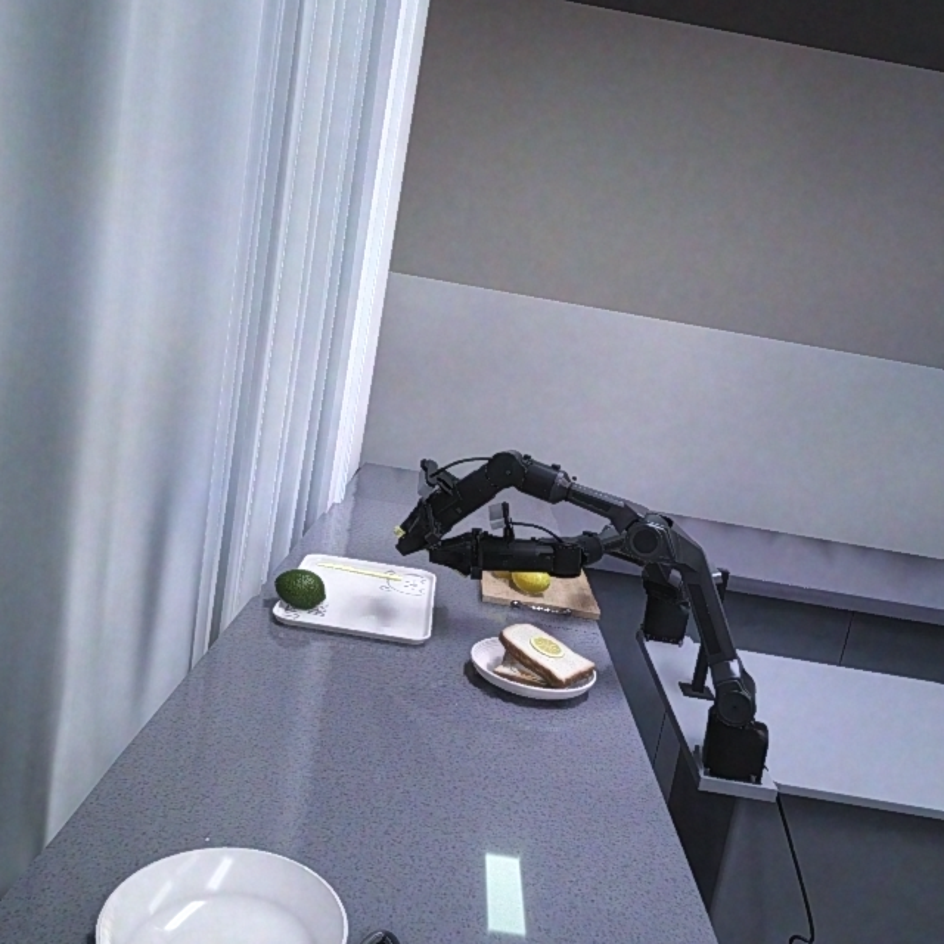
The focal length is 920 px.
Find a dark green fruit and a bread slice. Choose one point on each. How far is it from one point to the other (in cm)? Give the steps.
Dark green fruit: at (309, 596), depth ≈ 153.9 cm
Bread slice: at (573, 667), depth ≈ 140.3 cm
Difference across the image ≈ 43.5 cm
Depth difference = 153.9 - 140.3 = 13.6 cm
Straight-line distance = √(difference across the image² + depth difference²) = √(43.5² + 13.6²) = 45.6 cm
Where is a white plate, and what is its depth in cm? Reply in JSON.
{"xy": [486, 652], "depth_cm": 148.3}
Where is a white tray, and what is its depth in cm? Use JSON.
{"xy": [407, 604], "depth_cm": 167.9}
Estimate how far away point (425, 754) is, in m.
1.16
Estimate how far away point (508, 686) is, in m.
1.35
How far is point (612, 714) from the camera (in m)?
1.37
